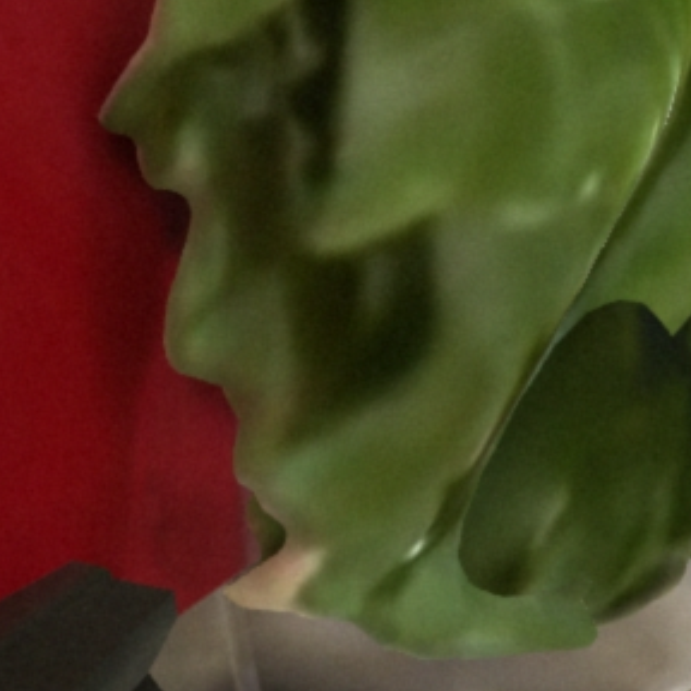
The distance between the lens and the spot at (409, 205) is 7.5 centimeters.
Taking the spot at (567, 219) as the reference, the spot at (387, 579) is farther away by 2.5 centimeters.
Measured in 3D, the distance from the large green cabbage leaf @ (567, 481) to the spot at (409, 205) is 4.3 centimeters.
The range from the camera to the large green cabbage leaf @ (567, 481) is 8.6 centimeters.
